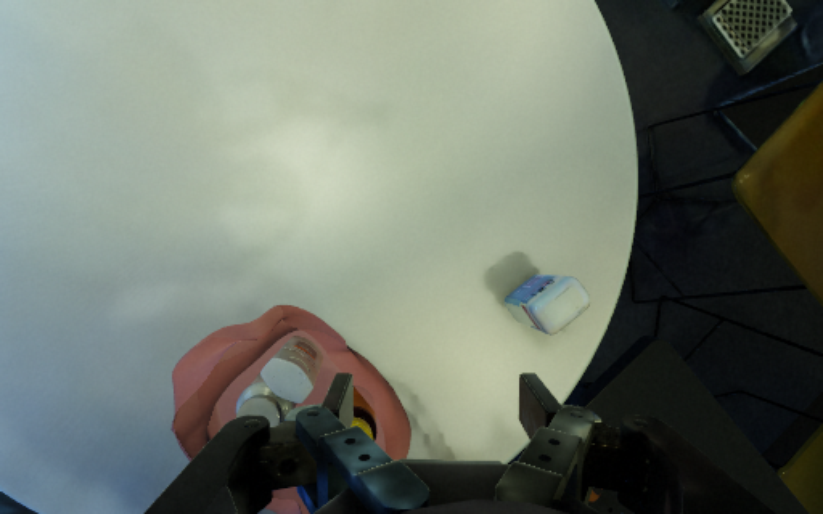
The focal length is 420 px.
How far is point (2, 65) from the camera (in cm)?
45.5
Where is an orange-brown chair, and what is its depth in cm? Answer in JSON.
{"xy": [793, 191], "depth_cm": 96.5}
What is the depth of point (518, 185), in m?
0.52
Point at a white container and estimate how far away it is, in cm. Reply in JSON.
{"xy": [307, 344], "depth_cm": 46.6}
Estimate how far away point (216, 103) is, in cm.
48.1
